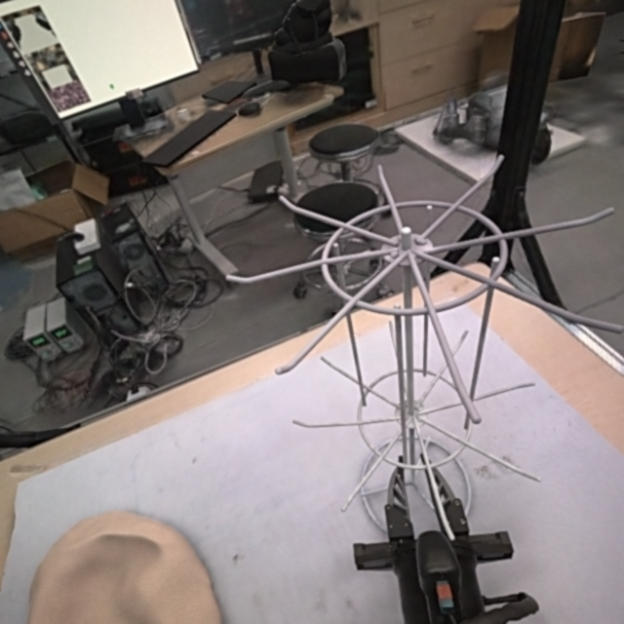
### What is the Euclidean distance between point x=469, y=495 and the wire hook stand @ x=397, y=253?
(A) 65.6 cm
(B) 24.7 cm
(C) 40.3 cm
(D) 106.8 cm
C

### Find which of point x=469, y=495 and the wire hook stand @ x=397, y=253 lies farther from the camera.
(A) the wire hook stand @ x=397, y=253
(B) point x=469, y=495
B

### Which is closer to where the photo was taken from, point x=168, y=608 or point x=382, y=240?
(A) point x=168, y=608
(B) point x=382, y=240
B

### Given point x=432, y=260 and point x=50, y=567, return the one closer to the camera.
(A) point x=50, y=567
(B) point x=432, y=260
B

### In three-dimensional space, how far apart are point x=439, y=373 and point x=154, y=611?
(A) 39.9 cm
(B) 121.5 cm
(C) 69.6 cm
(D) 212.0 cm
A

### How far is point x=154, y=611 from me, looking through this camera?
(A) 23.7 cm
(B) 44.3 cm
B

